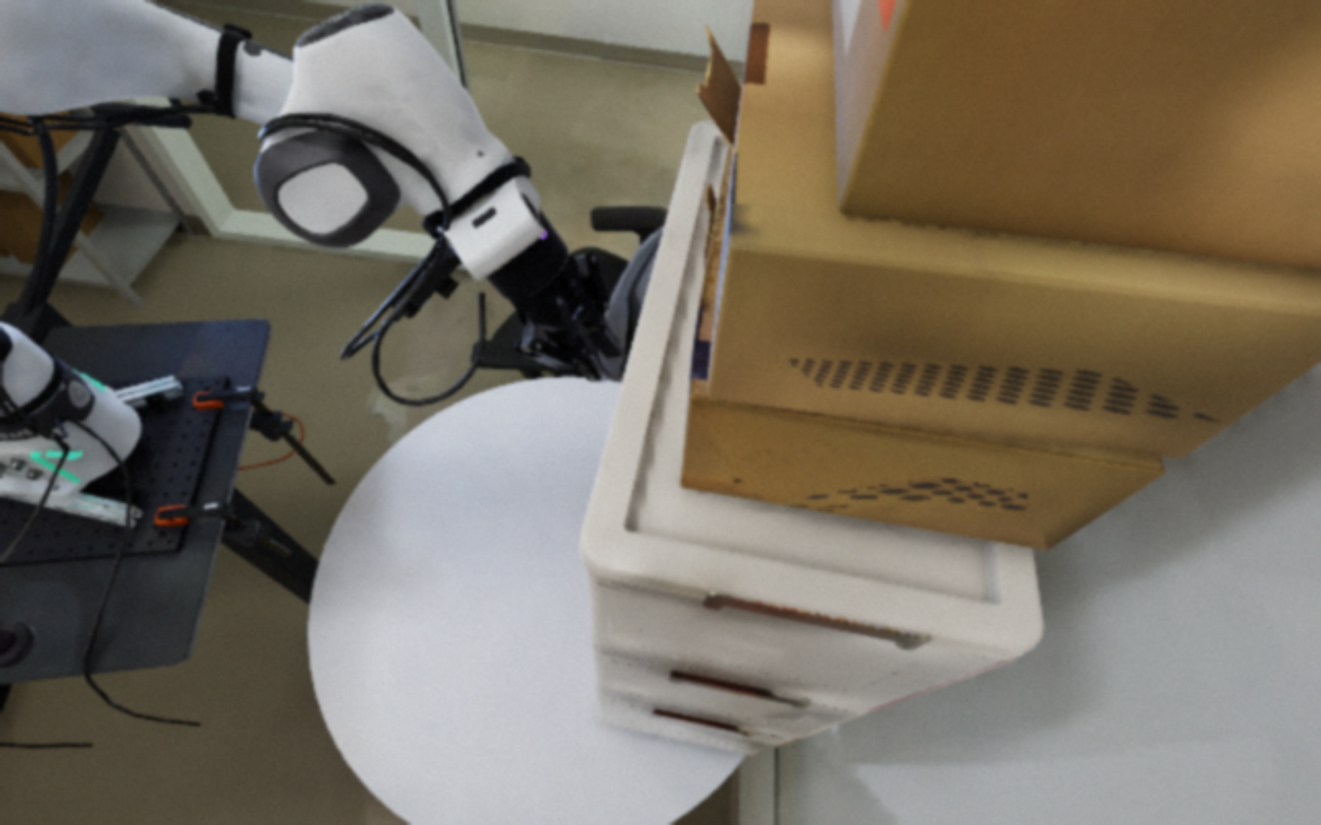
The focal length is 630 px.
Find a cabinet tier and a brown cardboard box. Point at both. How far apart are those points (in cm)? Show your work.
Cabinet tier: pixel (843, 673), depth ≈ 50.2 cm
Brown cardboard box: pixel (1078, 368), depth ≈ 27.5 cm
Difference in the image plane ≈ 23.1 cm
Depth difference = 50.2 - 27.5 = 22.7 cm
Distance = sqrt(difference in the image plane^2 + depth difference^2) = sqrt(23.1^2 + 22.7^2) = 32.4 cm
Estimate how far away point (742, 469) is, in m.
0.389
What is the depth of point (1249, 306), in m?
0.236
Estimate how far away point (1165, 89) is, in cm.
20.0
